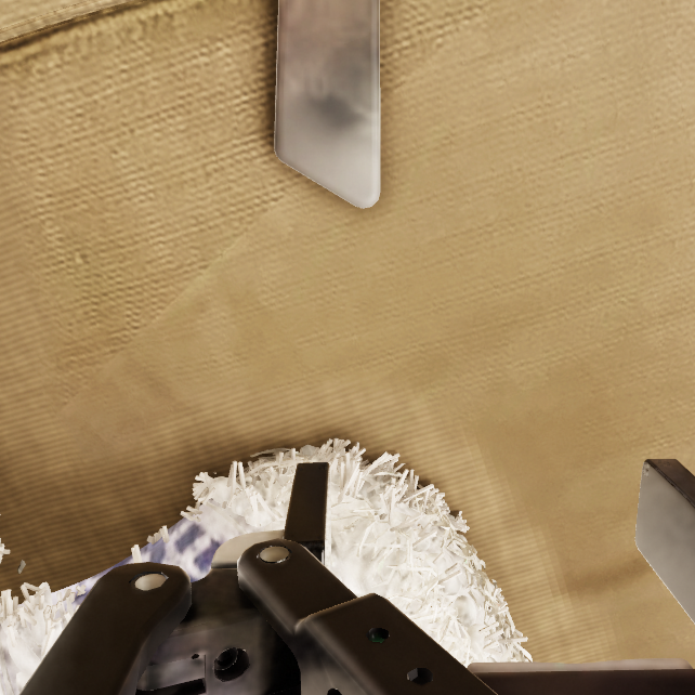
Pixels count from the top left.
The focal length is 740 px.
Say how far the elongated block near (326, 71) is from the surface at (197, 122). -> About 6.7 centimeters, straight-line.
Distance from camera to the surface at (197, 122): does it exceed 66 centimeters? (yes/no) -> No.
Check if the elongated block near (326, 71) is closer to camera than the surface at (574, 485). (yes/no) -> Yes.
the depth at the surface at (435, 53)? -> It's about 34.4 centimeters away.
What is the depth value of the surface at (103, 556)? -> That's 45.4 centimeters.
